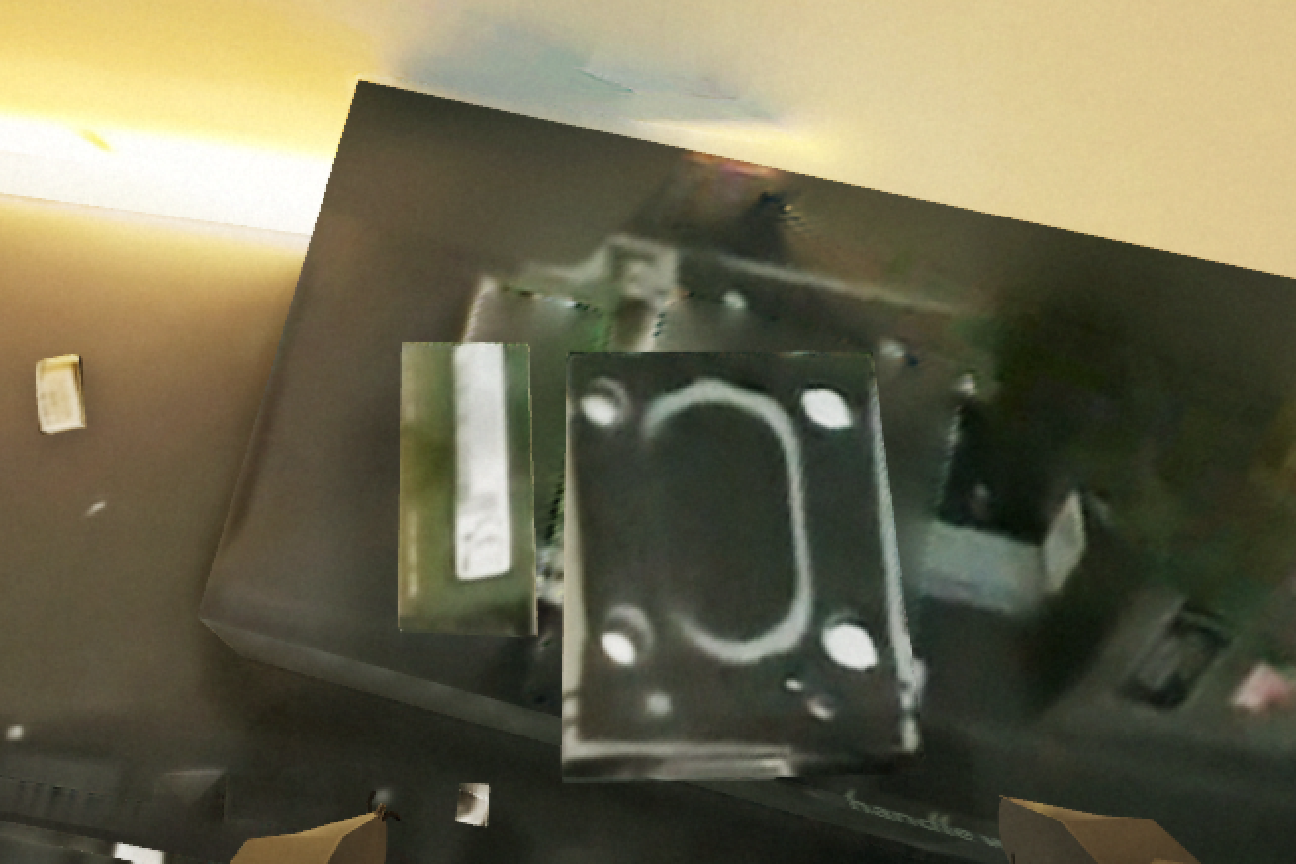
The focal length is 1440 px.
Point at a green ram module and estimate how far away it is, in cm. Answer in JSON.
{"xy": [471, 437], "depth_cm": 30.8}
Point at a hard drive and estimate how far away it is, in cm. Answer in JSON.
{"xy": [754, 532], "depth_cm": 29.9}
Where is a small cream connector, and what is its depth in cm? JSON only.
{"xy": [54, 414], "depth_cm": 35.1}
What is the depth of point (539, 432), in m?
0.31
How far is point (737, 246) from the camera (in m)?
0.33
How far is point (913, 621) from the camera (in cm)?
29.6
